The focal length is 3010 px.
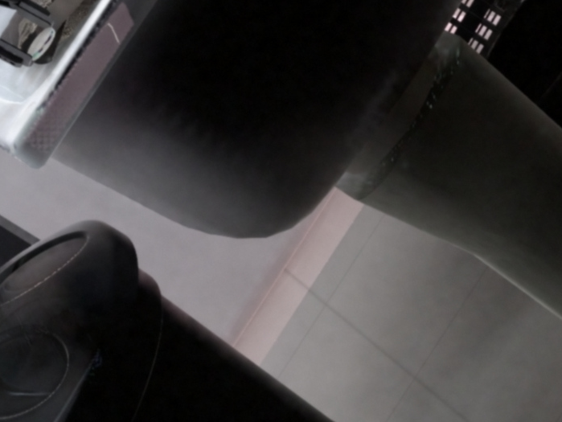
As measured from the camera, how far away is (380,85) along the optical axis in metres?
3.021

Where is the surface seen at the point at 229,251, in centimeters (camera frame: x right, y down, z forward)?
(-7.9, 6.2, 460.6)

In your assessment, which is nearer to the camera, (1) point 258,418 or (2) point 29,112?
(2) point 29,112

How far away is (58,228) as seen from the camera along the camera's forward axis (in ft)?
14.870

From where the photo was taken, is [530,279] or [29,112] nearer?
[29,112]

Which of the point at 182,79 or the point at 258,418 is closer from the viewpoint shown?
the point at 182,79

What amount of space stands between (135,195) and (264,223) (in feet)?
0.507

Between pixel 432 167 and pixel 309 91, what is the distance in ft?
0.534

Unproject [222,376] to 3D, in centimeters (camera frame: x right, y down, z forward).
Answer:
(-6.3, 17.7, 322.0)

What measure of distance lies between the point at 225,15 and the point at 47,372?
16.79 inches

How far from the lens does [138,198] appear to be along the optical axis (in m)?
3.127

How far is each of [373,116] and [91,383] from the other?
0.395 metres

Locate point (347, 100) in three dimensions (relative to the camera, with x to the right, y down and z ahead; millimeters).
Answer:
(67, -111, 3009)

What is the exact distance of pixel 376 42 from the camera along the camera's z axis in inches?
118.28

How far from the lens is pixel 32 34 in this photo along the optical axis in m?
3.238

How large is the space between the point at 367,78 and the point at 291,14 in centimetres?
10.5

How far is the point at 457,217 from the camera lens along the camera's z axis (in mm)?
3091

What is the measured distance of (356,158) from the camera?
3.095 meters

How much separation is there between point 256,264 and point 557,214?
5.056 ft

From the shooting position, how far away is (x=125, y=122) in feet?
9.704

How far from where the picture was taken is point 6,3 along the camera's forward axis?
3004 mm
